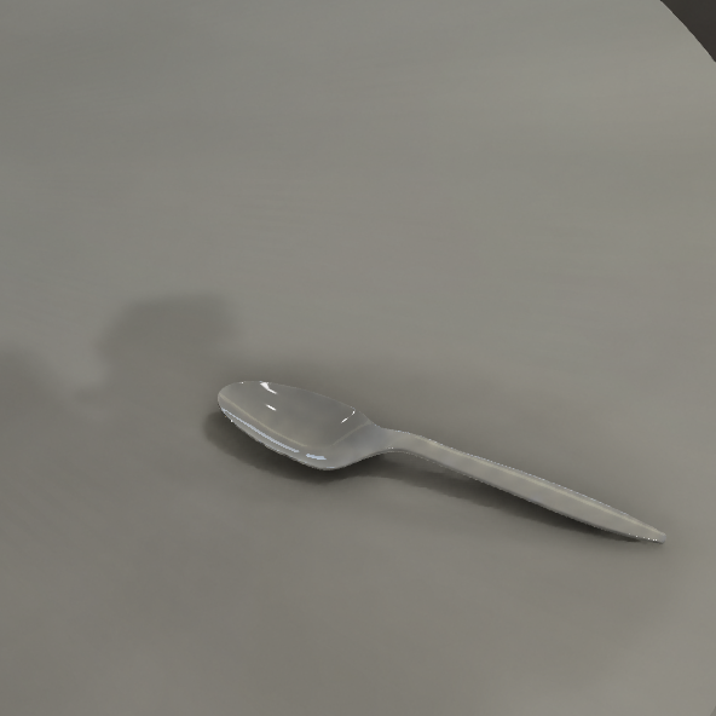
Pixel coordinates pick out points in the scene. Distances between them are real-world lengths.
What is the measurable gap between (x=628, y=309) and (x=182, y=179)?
0.588ft

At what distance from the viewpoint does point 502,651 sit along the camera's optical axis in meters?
0.46

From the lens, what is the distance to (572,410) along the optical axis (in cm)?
53.5

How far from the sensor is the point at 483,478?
0.49m

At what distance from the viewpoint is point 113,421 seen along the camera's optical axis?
1.719 feet

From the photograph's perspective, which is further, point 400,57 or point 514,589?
point 400,57

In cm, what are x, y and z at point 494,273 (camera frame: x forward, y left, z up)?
(58.9, -4.9, 3.0)

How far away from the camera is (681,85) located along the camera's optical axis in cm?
69.3

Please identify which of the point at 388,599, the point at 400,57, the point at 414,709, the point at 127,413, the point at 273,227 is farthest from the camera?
the point at 400,57

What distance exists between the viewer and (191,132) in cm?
65.4

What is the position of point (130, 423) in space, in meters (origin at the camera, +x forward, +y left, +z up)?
(0.523, 0.073, -0.021)

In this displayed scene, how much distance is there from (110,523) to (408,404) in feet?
0.35

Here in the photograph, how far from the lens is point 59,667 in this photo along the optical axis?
1.472ft

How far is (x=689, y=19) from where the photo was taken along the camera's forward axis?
1116 mm

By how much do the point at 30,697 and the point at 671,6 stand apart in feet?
2.66

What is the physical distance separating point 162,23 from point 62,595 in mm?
331

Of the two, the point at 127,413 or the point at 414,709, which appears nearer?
the point at 414,709
